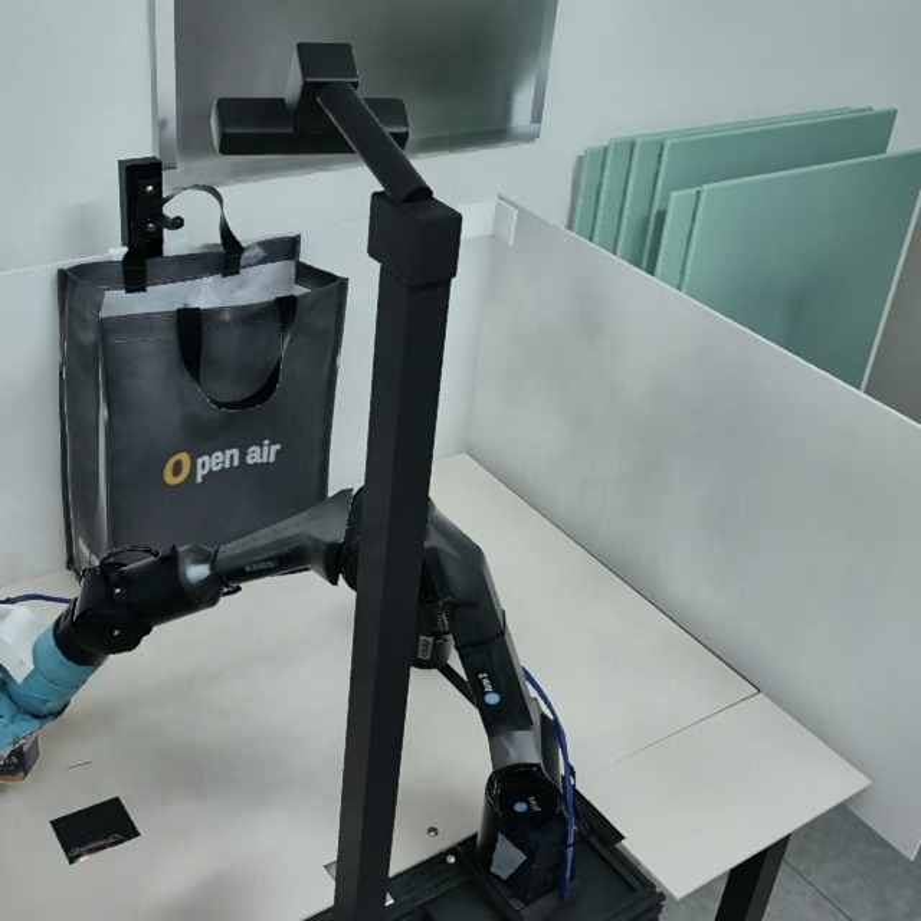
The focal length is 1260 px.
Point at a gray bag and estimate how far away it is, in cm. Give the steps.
Location: (156, 415)
Opposite edges: (59, 384), (336, 380)
Size in the image = sqrt((336 - 59)^2 + (384 - 380)^2) = 277 px
Physical size ≈ 31.3 cm
Depth = focal length * physical size / size in the image = 1260 * 31.3 / 277 = 142.4 cm
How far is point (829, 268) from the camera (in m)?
2.129
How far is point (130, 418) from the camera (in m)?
1.339
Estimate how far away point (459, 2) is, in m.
1.629
